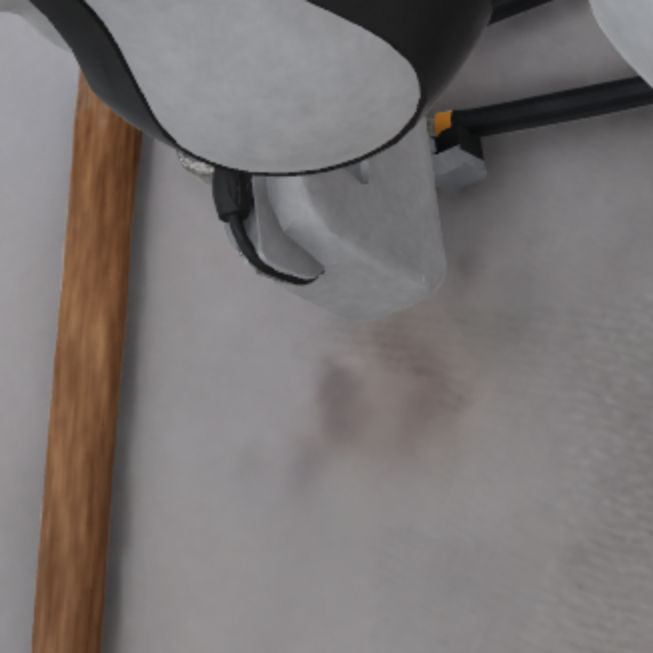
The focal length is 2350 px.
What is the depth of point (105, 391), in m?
0.83
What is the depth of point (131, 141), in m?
0.86
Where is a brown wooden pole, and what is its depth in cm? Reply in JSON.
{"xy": [83, 455], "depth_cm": 82.4}
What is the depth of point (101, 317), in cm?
84.1
